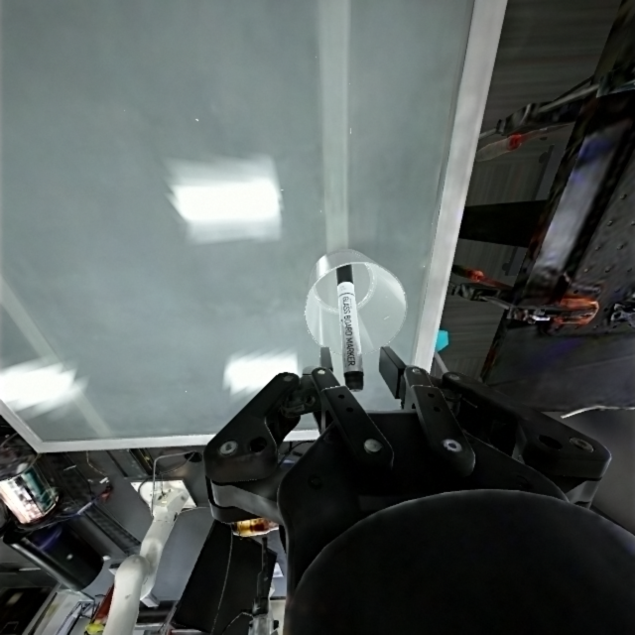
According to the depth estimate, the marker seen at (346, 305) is 19cm from the camera.
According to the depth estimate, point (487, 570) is 3cm from the camera.
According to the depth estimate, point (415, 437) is 8cm from the camera.
